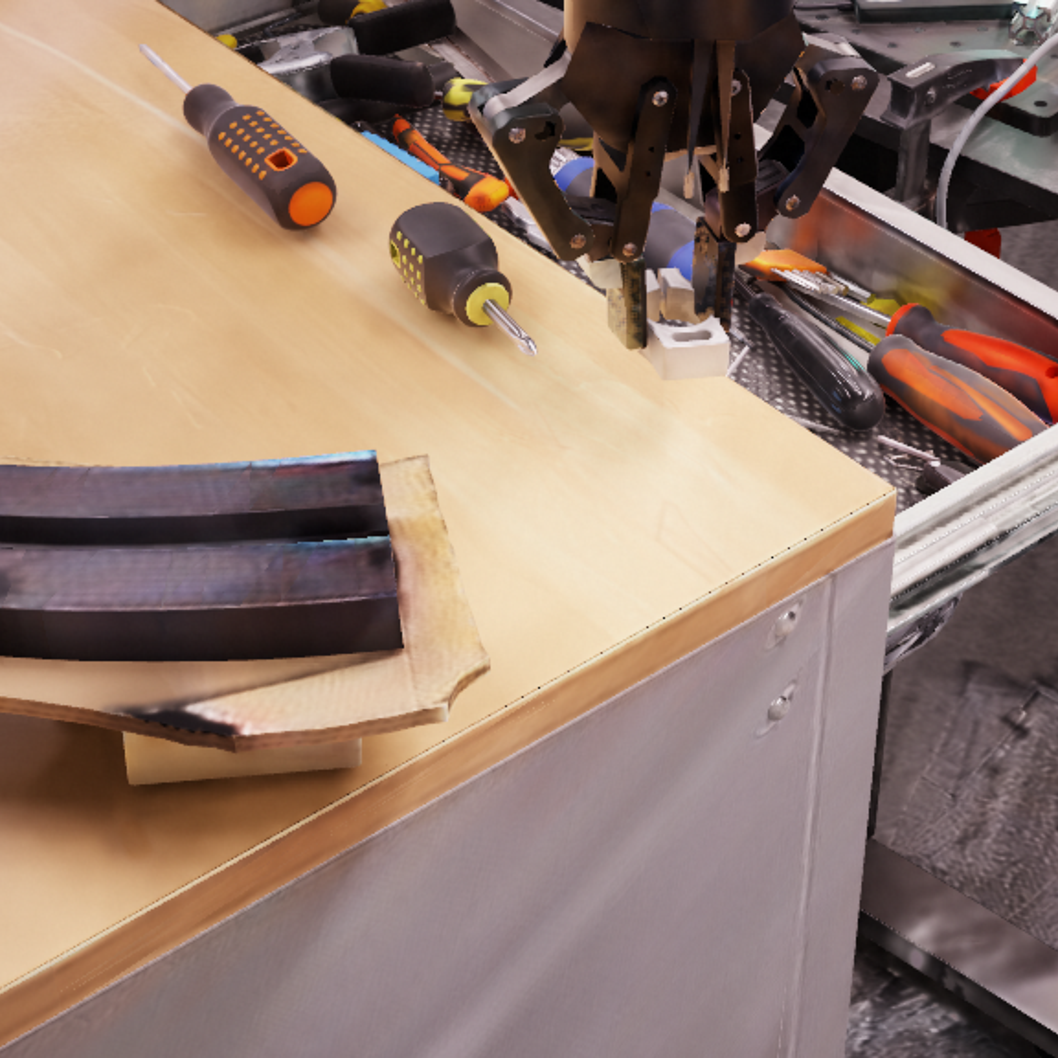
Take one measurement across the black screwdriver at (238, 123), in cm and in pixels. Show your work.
True size ~ 2.7 cm
Edges: (211, 152), (256, 106)
Size in the image = sqrt((256 - 211)**2 + (152 - 106)**2) = 64 px
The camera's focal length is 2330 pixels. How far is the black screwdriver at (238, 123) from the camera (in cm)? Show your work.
Depth = focal length * true size / size in the image = 2330 * 2.7 / 64 = 98.3 cm
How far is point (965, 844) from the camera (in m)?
1.886
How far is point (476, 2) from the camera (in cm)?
129.4
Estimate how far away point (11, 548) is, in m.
0.667
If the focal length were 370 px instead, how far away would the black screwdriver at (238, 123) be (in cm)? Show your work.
Depth = focal length * true size / size in the image = 370 * 2.7 / 64 = 15.6 cm
